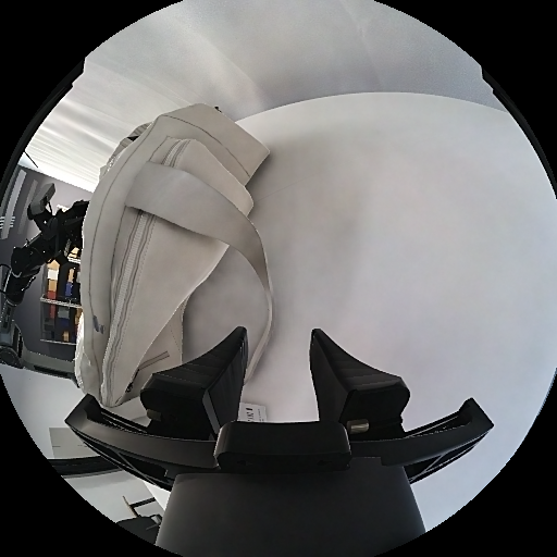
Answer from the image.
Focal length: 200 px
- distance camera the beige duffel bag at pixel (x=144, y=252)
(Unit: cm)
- 12.3 cm
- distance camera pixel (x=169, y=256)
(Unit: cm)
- 14.5 cm
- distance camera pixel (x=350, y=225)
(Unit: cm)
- 19.3 cm
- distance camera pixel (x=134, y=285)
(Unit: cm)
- 12.2 cm
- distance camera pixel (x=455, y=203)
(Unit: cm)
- 13.5 cm
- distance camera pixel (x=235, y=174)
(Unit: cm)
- 24.5 cm
